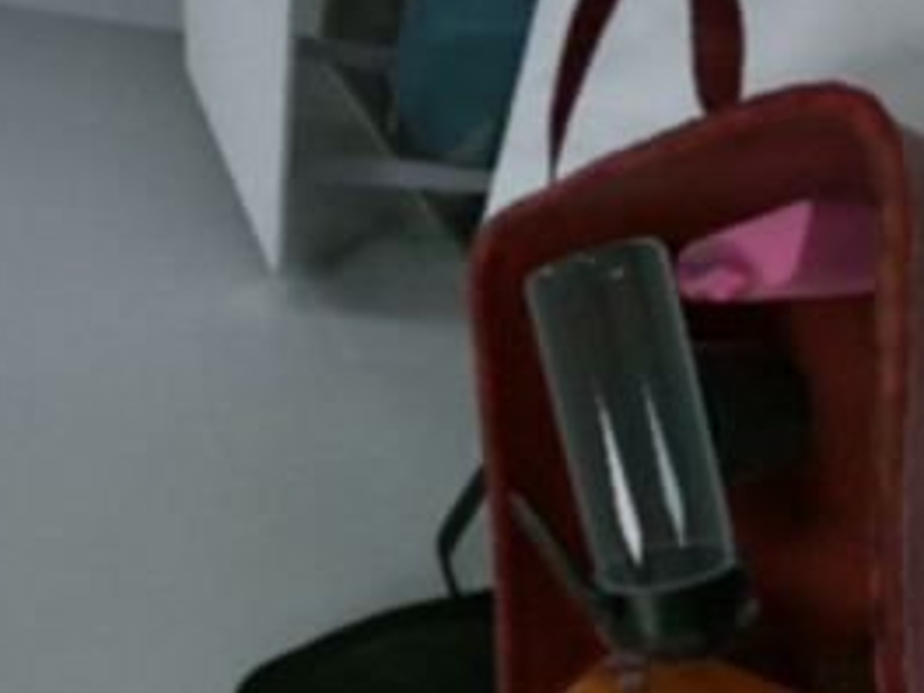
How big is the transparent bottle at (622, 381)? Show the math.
Actual size ≈ 16.7 cm
Opposite edges: (590, 248), (672, 587)
Size in pixels = √((672 − 590)² + (587 − 248)²) = 349 px
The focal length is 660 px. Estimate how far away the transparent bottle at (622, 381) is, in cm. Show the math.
Distance from the camera = focal length × actual size / size in pixels = 660 × 16.7 / 349 = 31.6 cm
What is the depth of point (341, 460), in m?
1.456
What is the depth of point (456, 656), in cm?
103.4
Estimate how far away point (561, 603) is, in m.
0.441
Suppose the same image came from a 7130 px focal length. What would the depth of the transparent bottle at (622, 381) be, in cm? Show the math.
Distance from the camera = focal length × actual size / size in pixels = 7130 × 16.7 / 349 = 341.2 cm
